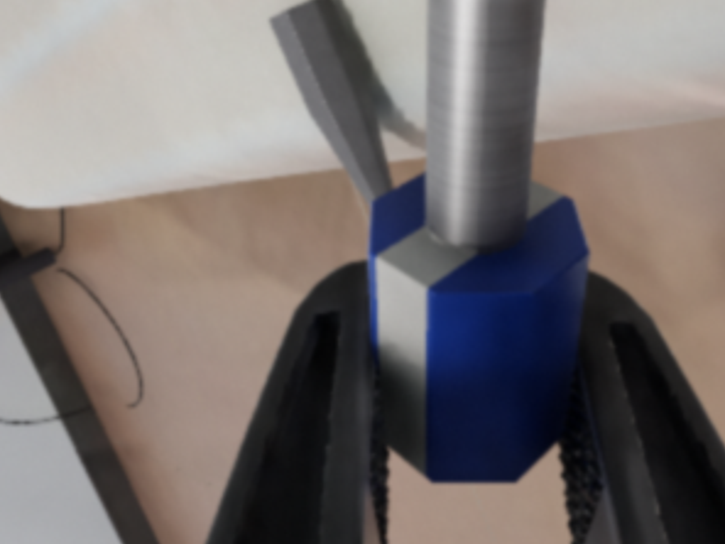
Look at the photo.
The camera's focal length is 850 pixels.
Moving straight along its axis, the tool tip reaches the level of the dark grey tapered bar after 0.138m.
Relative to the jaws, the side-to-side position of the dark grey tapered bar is 0.022m left.
